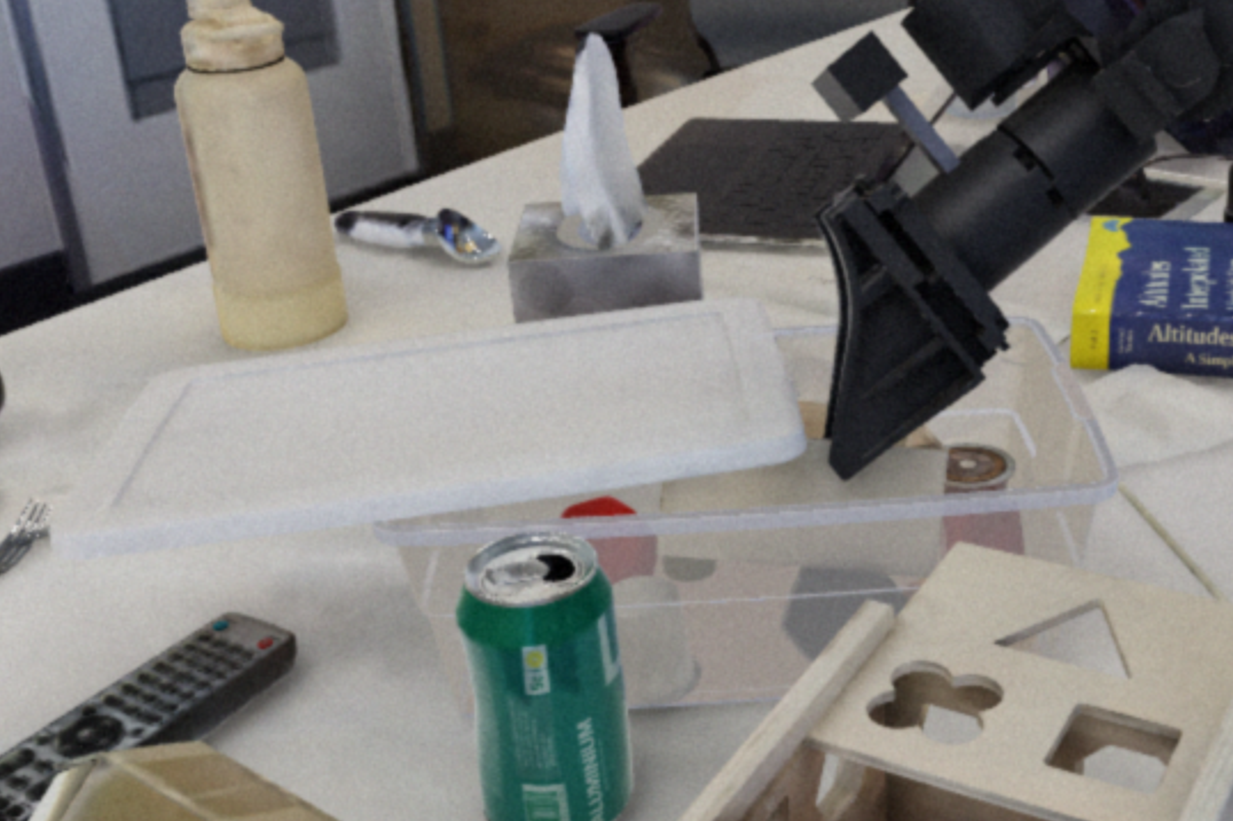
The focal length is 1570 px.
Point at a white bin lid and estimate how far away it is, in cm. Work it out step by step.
Position in the image: (454, 386)
Endpoints: (87, 470), (792, 376)
Apparent size = √((792 - 87)² + (470 - 376)²) = 711 px
Actual size ≈ 33.4 cm
Distance from the camera = focal length × actual size / apparent size = 1570 × 33.4 / 711 = 73.8 cm
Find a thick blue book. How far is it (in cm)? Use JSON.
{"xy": [1211, 296], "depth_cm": 104.9}
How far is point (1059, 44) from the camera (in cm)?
70.0
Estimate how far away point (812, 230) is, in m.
1.297
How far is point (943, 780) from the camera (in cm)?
48.6
